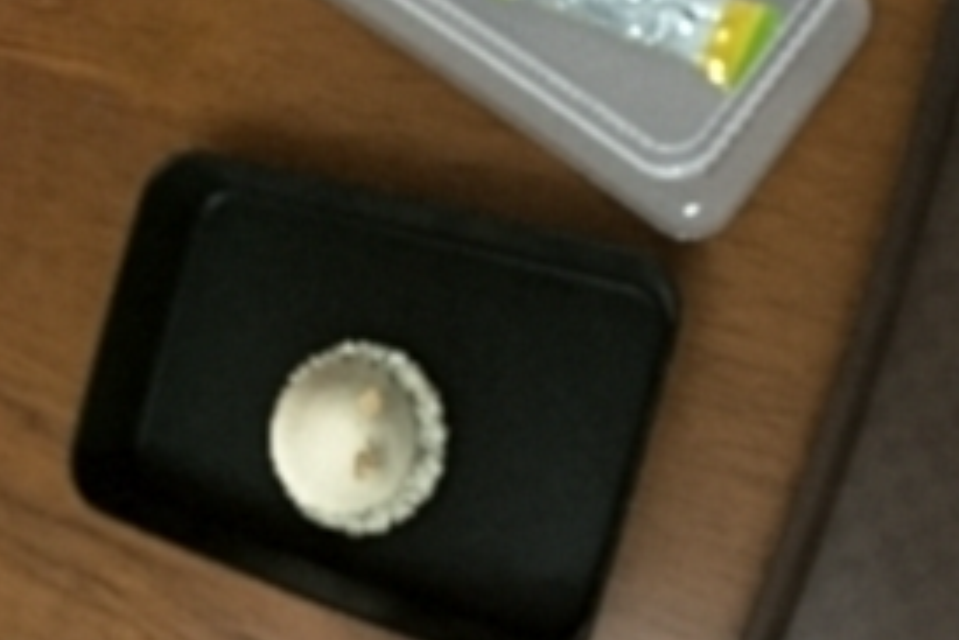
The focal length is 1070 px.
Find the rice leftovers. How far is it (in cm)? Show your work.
Pixel: (316, 396)
Endpoints: (328, 520), (391, 353)
Size in pixels = sqrt((391 - 328)^2 + (520 - 353)^2) = 178 px
Physical size: about 8.6 cm
Distance = focal length * physical size / size in pixels = 1070 * 8.6 / 178 = 51.7 cm
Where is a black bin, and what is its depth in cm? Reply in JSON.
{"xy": [274, 243], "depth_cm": 54.0}
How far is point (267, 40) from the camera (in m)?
0.563
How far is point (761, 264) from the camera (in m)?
0.470
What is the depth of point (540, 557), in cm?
47.9
